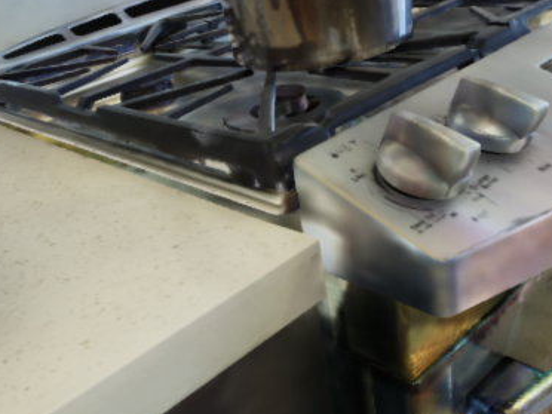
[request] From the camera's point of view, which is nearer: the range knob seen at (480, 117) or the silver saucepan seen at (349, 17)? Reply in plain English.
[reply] the range knob
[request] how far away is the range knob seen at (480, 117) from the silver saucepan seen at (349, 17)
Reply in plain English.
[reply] It comes to 5.5 inches.
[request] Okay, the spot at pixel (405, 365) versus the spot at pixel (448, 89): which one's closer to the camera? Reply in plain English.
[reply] It's the spot at pixel (405, 365).
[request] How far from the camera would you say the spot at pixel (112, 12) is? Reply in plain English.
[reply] Somewhere near 34.3 inches.
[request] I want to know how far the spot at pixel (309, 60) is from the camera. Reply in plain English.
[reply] It's roughly 19.2 inches from the lens.
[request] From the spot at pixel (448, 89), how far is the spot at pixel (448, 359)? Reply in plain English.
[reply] Looks like 7.2 inches.
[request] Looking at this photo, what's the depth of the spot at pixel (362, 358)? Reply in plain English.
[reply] That's 15.8 inches.
